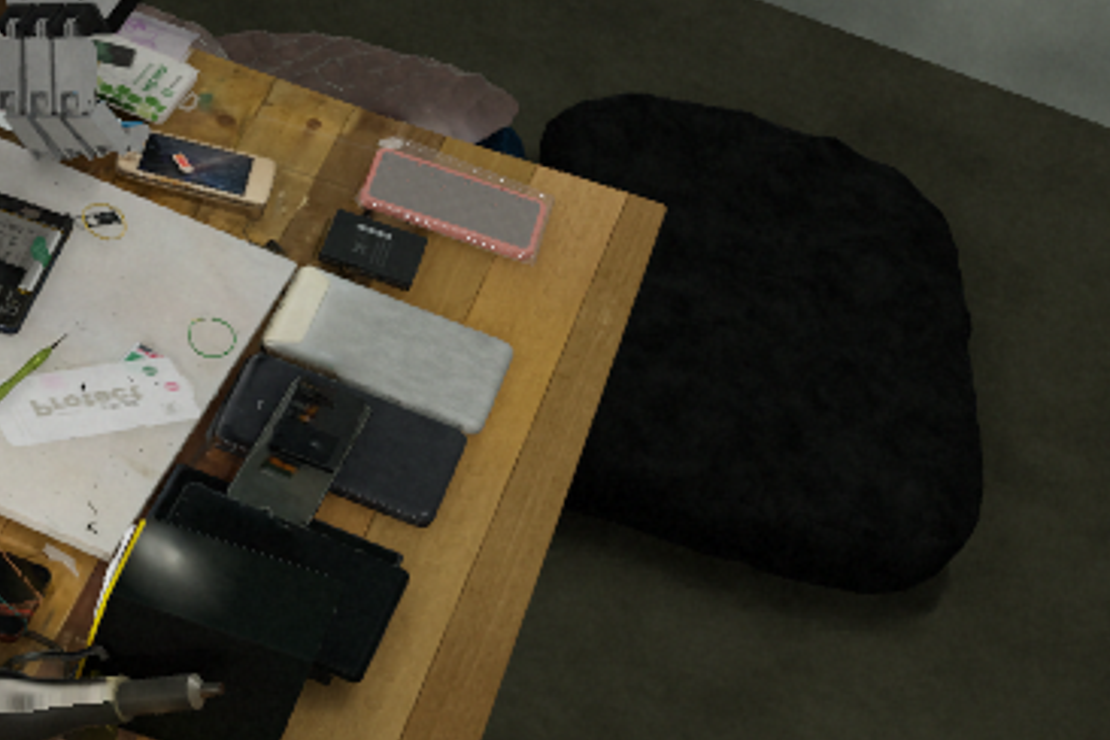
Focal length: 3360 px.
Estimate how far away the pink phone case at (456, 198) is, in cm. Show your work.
Actual size ≈ 16.3 cm
Edge pixels: (370, 167), (545, 230)
Apparent size = √((545 − 370)² + (230 − 167)²) = 186 px
Depth = focal length × actual size / apparent size = 3360 × 16.3 / 186 = 294.5 cm
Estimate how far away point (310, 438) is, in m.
2.638
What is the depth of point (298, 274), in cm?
281.3
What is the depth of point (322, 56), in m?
3.902
